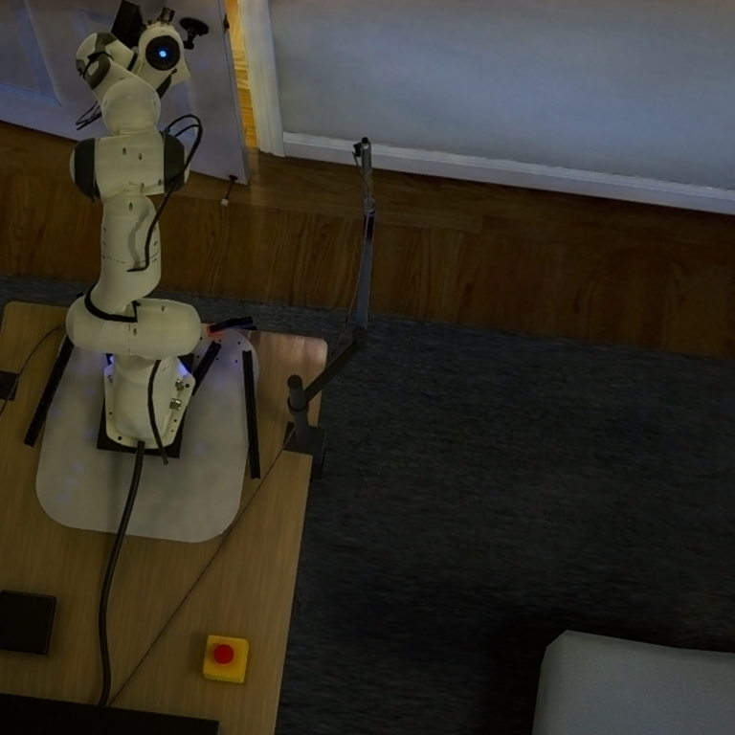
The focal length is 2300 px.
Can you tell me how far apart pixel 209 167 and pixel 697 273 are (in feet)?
4.04

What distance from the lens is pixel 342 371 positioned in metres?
5.59

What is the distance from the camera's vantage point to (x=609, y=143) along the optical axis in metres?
5.42

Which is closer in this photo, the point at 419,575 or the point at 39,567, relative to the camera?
the point at 39,567

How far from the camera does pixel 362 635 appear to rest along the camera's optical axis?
5.40 meters

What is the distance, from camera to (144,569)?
464.7cm

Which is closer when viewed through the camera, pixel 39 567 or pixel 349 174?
pixel 39 567

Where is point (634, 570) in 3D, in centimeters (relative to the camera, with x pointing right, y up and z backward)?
(63.3, -48.2, -544.0)

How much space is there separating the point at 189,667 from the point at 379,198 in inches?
61.93

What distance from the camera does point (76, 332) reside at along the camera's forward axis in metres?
4.36

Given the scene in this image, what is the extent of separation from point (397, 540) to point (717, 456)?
795 millimetres

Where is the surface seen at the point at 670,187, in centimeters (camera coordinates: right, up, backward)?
(73.8, 44.0, -560.1)

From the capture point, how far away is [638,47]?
4.91 m

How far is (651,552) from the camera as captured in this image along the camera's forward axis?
545.3cm

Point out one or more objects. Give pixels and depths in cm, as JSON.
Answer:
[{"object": "emergency stop box", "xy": [219, 659], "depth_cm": 450.4}]

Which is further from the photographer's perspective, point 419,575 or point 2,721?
point 419,575

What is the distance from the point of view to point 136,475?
15.174ft

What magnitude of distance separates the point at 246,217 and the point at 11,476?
48.99 inches
